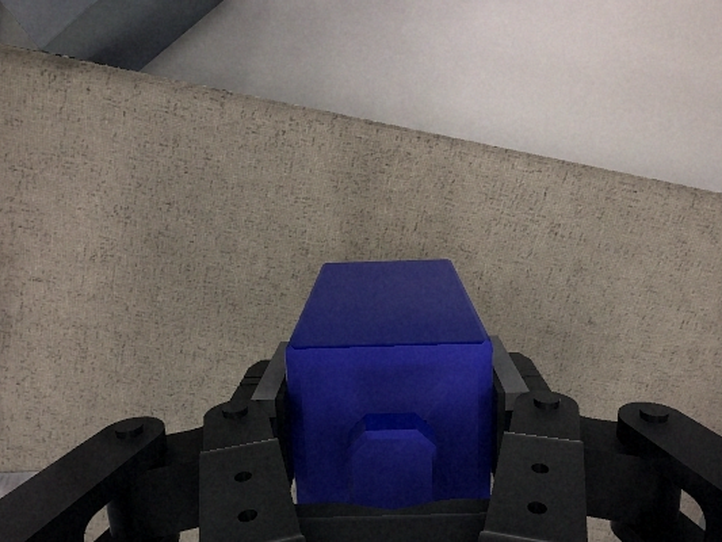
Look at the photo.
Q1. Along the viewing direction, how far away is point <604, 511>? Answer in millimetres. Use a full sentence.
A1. Seen from the camera, point <604, 511> lies at a depth of 104 mm.

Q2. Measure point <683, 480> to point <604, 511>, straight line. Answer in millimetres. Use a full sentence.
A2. The 3D distance between point <683, 480> and point <604, 511> comes to 20 mm.

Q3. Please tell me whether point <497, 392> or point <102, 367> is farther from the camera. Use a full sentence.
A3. Of the two, point <497, 392> and point <102, 367>, the farther is point <102, 367>.

